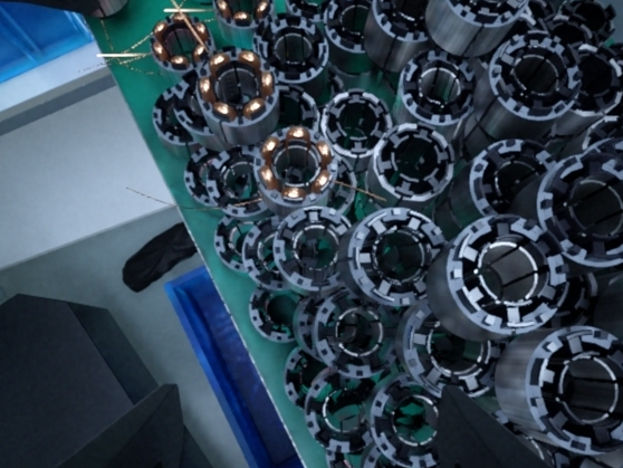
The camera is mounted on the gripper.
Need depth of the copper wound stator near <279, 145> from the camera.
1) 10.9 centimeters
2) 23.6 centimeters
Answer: 2
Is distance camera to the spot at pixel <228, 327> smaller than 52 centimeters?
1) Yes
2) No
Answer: 2
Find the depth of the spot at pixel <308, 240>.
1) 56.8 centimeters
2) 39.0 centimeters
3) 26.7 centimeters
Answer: 3
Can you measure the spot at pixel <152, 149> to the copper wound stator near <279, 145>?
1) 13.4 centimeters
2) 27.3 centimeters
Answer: 1
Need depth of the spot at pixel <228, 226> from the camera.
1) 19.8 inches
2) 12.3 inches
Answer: 2
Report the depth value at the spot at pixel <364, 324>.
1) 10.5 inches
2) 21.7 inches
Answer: 1
